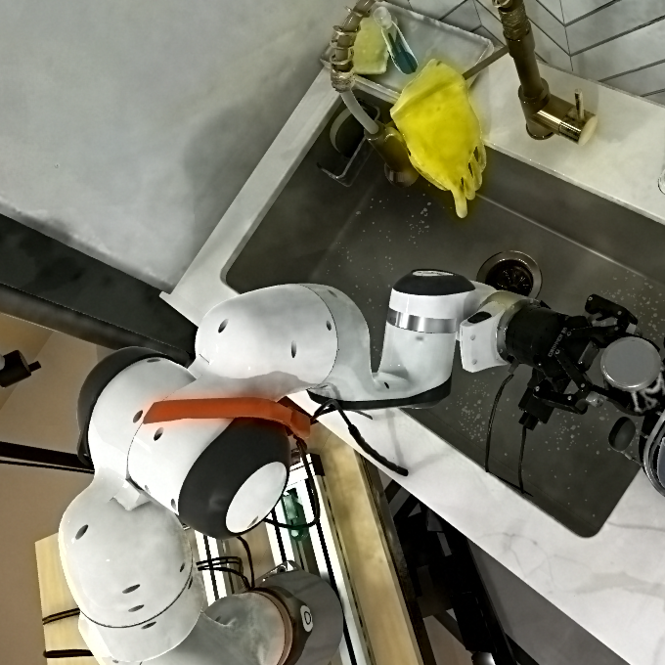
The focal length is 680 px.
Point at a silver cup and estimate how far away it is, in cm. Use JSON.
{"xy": [651, 383], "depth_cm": 67.9}
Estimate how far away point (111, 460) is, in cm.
58.9
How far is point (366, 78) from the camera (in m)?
1.133
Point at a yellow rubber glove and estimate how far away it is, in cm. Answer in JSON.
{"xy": [440, 89], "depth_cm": 83.3}
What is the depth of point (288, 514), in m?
1.140
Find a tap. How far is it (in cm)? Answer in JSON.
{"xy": [519, 41], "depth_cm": 80.0}
